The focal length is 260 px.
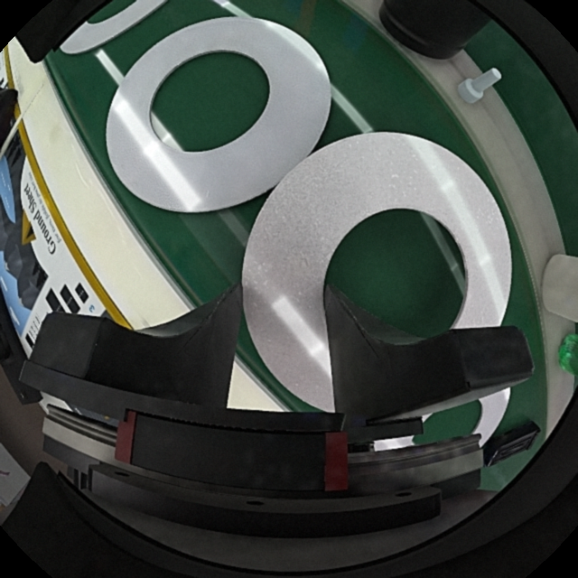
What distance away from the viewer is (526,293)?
0.20m

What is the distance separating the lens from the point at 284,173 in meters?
0.17

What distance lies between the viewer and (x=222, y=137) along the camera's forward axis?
0.17m

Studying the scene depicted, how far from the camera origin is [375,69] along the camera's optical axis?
6.15 inches

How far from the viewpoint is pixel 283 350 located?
15.9 centimetres

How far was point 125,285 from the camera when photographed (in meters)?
0.19

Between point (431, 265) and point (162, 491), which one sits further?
point (431, 265)

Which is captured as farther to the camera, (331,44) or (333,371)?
(331,44)

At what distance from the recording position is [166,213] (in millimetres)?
183

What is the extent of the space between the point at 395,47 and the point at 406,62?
2.1 centimetres

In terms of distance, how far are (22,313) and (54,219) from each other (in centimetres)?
14.7

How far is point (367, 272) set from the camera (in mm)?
195

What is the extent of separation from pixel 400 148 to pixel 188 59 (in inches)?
7.71

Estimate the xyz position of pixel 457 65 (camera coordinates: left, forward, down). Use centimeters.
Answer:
(-16.8, 14.6, -22.3)

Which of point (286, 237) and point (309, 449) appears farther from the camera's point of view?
point (286, 237)

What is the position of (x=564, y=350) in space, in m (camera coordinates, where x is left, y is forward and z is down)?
(-0.384, 0.201, 0.086)

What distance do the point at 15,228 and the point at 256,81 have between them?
0.32 metres
